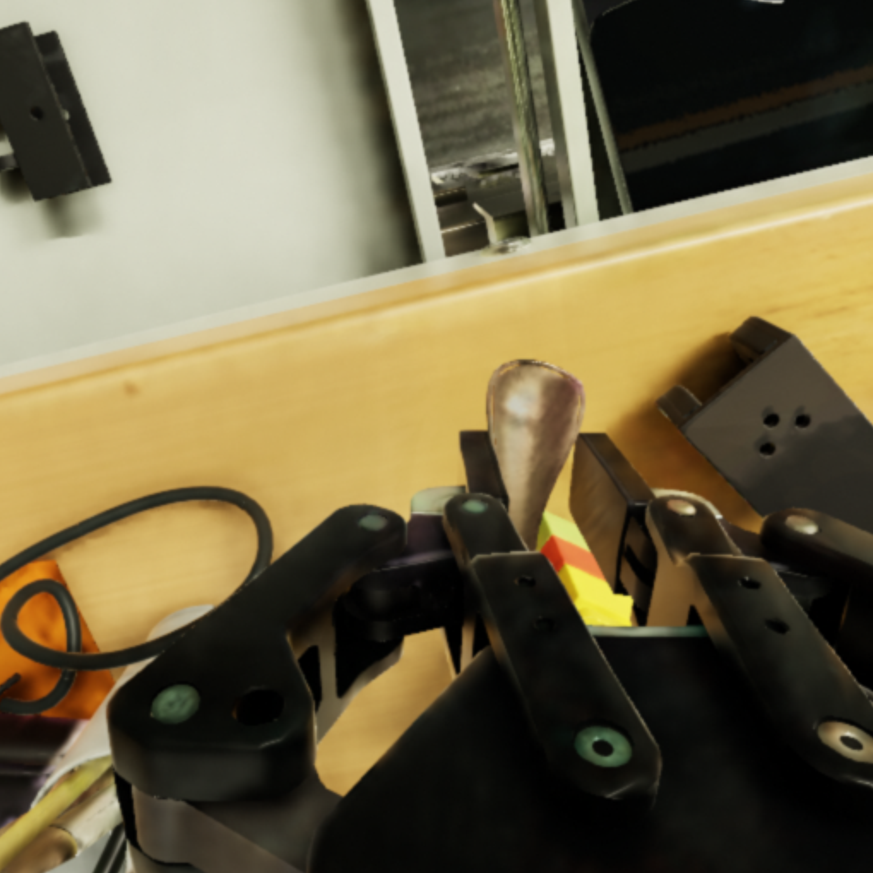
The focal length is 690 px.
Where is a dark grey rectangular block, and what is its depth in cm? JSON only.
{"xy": [798, 437], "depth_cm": 22.0}
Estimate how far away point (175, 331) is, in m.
0.305
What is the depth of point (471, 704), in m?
0.083
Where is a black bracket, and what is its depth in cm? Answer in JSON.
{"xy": [71, 149], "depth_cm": 34.3}
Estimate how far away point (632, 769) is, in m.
0.066
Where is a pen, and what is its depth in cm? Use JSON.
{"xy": [115, 843], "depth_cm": 24.0}
